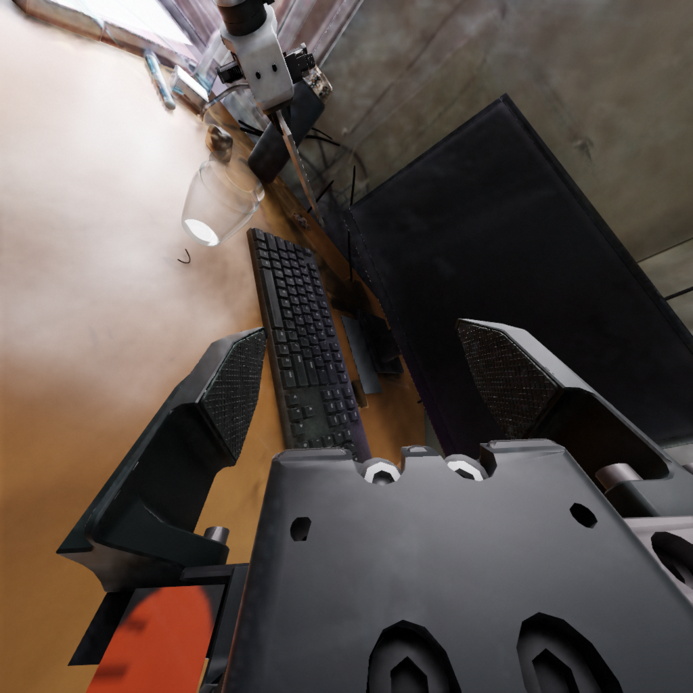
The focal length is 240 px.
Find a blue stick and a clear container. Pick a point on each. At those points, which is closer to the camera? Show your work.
Blue stick: pixel (167, 102), depth ≈ 38.7 cm
Clear container: pixel (216, 199), depth ≈ 27.1 cm
Comparison: 27.1 < 38.7
Answer: clear container
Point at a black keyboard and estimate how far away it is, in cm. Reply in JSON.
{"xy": [327, 399], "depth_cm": 34.6}
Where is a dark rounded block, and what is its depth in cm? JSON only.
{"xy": [214, 138], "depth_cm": 42.1}
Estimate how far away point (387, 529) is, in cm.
2.2
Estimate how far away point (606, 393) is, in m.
0.299
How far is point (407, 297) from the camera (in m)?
0.417
